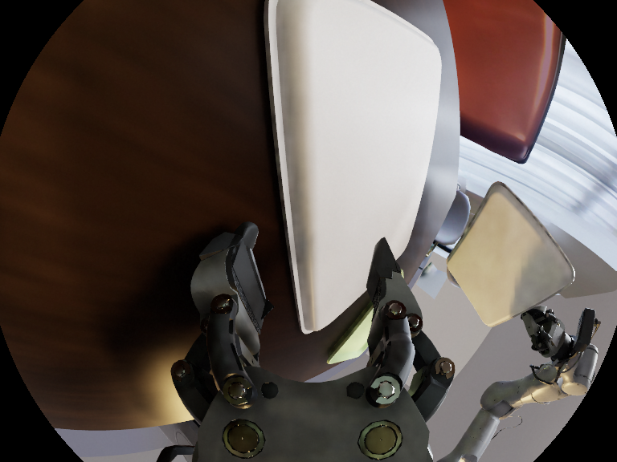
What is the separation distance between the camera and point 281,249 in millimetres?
144

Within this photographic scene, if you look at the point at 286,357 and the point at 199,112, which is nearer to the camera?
the point at 199,112

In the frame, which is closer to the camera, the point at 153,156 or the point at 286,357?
the point at 153,156

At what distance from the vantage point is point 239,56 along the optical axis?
0.069 metres

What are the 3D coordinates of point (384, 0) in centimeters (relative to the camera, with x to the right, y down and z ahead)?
(5.6, -17.0, 9.2)

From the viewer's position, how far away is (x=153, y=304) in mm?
92

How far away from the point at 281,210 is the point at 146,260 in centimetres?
7.9

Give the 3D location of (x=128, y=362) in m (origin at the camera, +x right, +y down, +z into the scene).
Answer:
(-0.113, 0.083, 0.089)

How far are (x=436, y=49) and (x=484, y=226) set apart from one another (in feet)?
1.025

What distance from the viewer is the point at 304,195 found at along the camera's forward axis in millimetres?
118

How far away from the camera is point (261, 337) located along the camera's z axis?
17.7 cm

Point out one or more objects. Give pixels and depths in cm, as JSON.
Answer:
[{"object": "white tray", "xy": [336, 191], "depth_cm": 13.0}]

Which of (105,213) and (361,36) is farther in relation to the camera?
(361,36)

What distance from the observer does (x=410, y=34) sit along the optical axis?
10.6cm

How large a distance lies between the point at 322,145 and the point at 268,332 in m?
0.159

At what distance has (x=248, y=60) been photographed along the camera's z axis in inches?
2.86

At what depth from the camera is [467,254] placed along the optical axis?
0.390 metres

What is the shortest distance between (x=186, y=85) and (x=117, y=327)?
0.121 m
